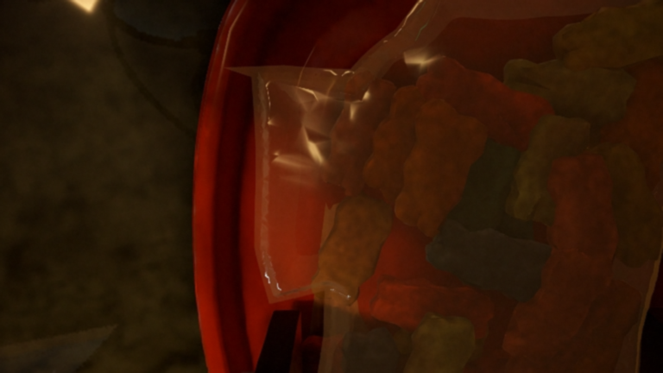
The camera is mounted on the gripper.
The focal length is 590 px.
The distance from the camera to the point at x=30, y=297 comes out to 16.3 centimetres.
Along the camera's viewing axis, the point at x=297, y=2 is 14.2 centimetres out.
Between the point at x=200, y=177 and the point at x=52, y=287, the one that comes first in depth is the point at x=200, y=177.
